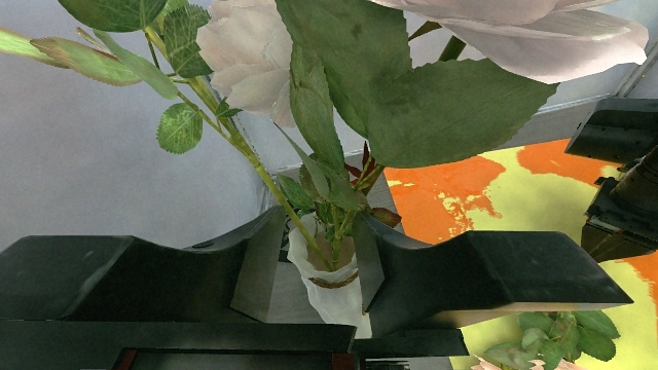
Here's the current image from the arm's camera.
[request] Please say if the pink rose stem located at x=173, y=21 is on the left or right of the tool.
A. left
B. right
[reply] A. left
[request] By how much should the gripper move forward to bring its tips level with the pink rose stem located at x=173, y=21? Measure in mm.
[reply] 17mm.
